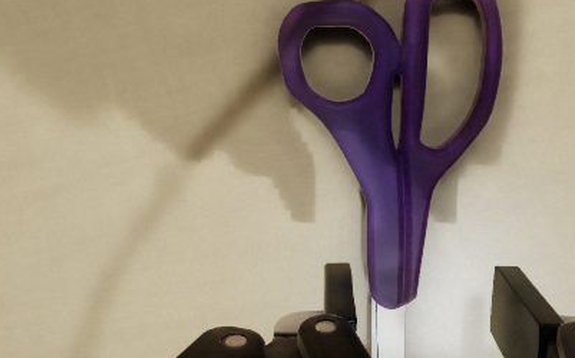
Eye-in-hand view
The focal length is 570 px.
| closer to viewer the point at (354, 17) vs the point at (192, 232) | point at (354, 17) |
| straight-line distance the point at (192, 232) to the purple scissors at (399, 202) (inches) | 2.9 |
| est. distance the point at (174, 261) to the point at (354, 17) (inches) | 4.2 |
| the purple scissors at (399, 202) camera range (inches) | 7.5 |
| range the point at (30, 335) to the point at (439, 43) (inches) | 7.1 |
